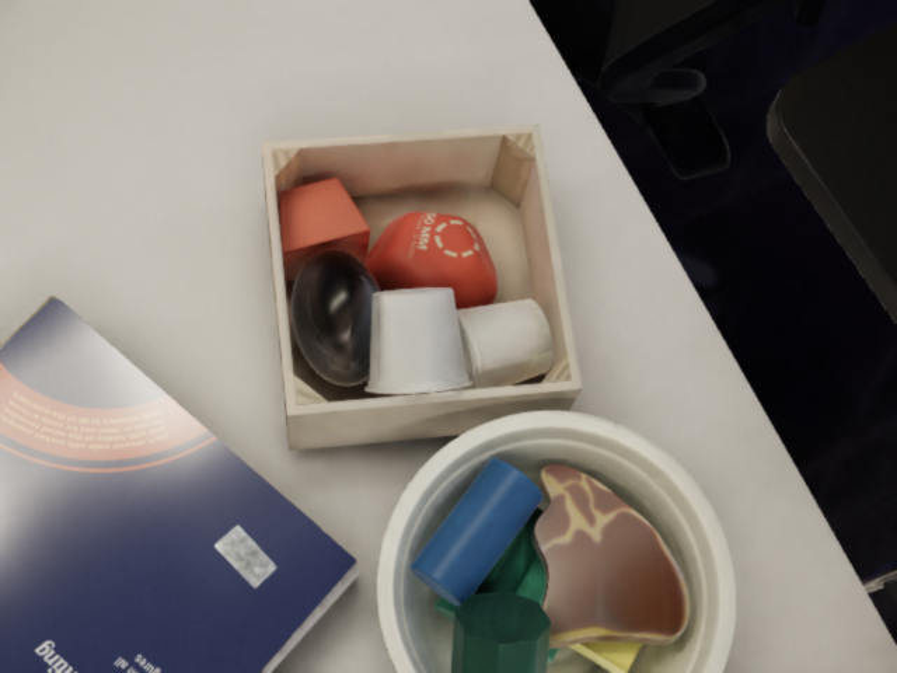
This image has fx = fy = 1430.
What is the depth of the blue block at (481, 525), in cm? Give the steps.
True span ≈ 6.4 cm
Opposite edges: (433, 591), (522, 472)
Span in pixels = √((522 − 433)² + (591 − 472)²) = 149 px
Depth = focal length × true span ÷ span in pixels = 1430 × 6.4 ÷ 149 = 61.4 cm
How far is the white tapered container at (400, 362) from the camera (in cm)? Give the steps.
True span ≈ 4.1 cm
Opposite edges: (370, 343), (460, 337)
Span in pixels = √((460 − 370)² + (343 − 337)²) = 90 px
Depth = focal length × true span ÷ span in pixels = 1430 × 4.1 ÷ 90 = 65.1 cm
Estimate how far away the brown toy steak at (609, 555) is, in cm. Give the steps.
True span ≈ 6.8 cm
Opposite edges: (607, 488), (613, 642)
Span in pixels = √((613 − 607)² + (642 − 488)²) = 154 px
Depth = focal length × true span ÷ span in pixels = 1430 × 6.8 ÷ 154 = 63.1 cm
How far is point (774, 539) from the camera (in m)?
0.686
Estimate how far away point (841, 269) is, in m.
1.569
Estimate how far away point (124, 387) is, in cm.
63.2
